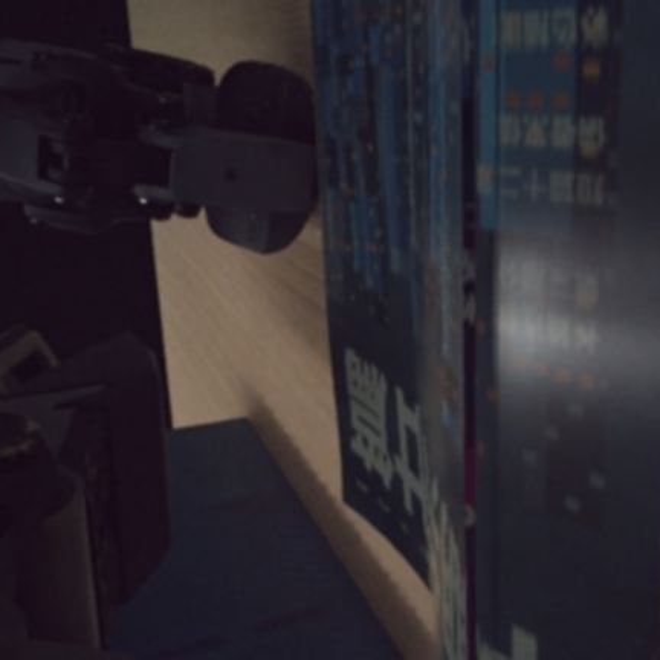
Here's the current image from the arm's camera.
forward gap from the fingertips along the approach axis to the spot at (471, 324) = 2.5 centimetres
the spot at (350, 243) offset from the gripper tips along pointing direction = 14.6 centimetres
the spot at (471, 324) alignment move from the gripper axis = 0.7 centimetres right, 0.4 centimetres up
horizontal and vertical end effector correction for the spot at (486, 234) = 0.9 centimetres right, 2.0 centimetres up
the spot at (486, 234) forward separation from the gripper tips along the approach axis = 1.9 centimetres
